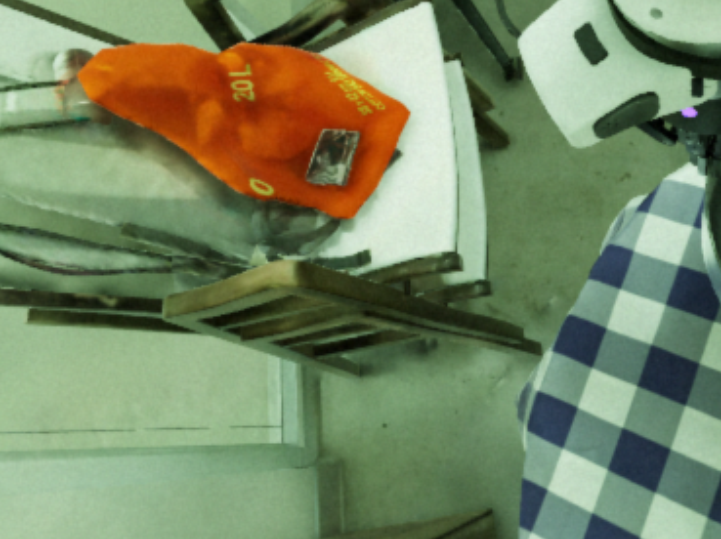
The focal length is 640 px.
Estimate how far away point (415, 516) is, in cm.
135.9
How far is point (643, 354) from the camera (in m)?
0.592
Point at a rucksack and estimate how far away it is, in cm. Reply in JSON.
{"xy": [147, 168], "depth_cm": 91.0}
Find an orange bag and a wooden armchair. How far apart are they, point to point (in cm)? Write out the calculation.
Orange bag: at (313, 129), depth ≈ 98.8 cm
Wooden armchair: at (274, 332), depth ≈ 91.9 cm
Offset across the image ≈ 30.7 cm
Depth offset = 98.8 - 91.9 = 6.9 cm
Total distance = √(offset across the image² + depth offset²) = √(30.7² + 6.9²) = 31.5 cm
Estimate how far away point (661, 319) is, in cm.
59.5
